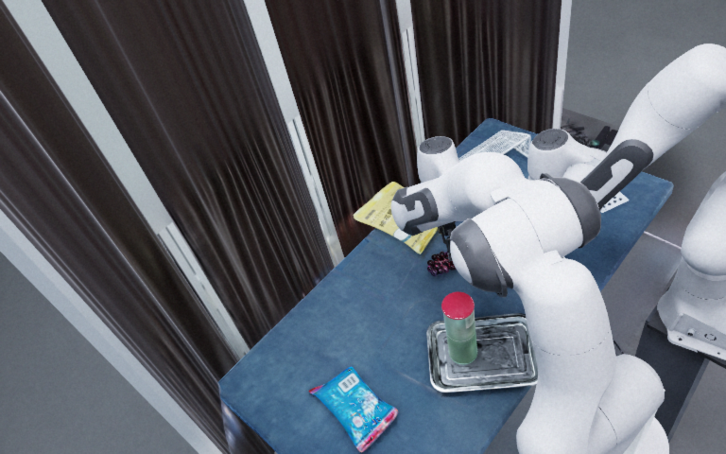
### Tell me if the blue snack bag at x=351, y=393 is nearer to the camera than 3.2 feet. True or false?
false

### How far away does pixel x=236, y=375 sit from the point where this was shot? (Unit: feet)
5.0 feet

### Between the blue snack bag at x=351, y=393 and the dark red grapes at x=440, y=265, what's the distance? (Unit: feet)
1.3 feet

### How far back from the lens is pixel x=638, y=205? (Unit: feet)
5.4 feet

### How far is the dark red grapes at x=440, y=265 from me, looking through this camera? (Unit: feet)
5.3 feet

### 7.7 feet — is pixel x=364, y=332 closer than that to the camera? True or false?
true

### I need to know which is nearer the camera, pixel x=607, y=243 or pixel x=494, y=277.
pixel x=494, y=277

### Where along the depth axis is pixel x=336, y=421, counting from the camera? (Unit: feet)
4.6 feet

